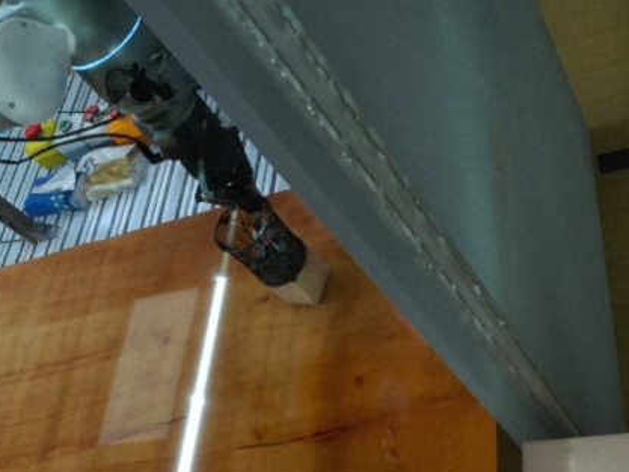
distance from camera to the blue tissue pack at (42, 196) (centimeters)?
Roughly 163.1 centimetres.

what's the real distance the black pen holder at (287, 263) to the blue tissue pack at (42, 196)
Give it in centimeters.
Roughly 73.9 centimetres.

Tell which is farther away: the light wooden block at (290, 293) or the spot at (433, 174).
The light wooden block at (290, 293).

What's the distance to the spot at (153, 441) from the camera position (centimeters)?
Roughly 118.3 centimetres.

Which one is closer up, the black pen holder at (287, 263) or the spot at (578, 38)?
The black pen holder at (287, 263).

